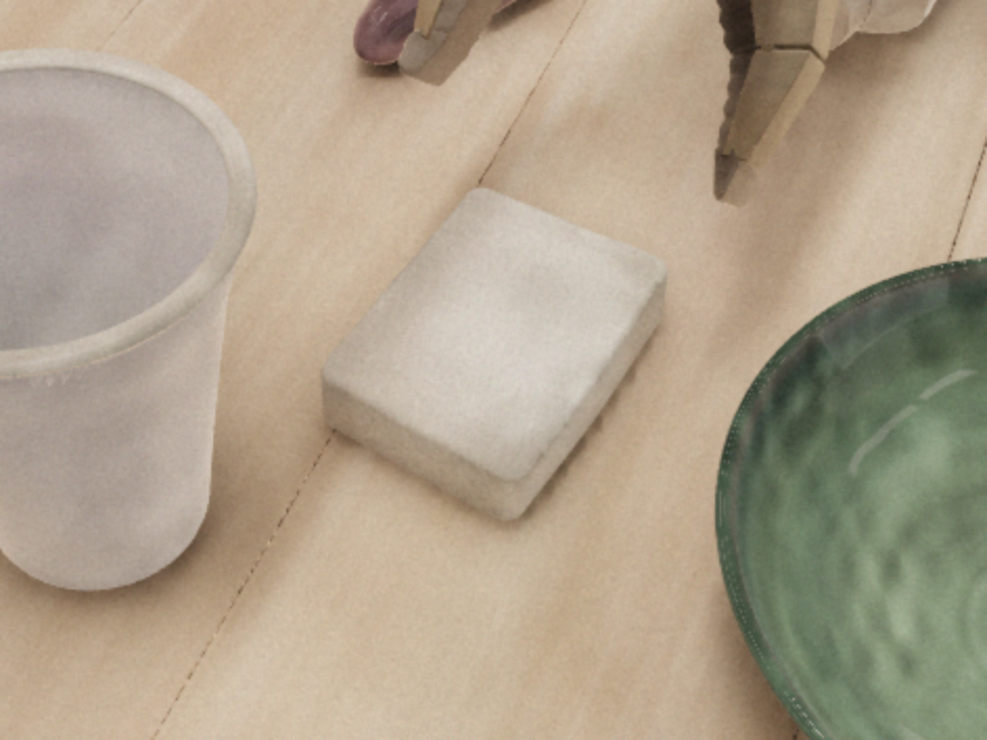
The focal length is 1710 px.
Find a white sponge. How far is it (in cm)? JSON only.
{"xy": [461, 368], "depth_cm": 50.1}
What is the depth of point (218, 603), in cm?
47.8
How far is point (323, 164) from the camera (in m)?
0.586
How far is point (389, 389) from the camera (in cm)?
49.5
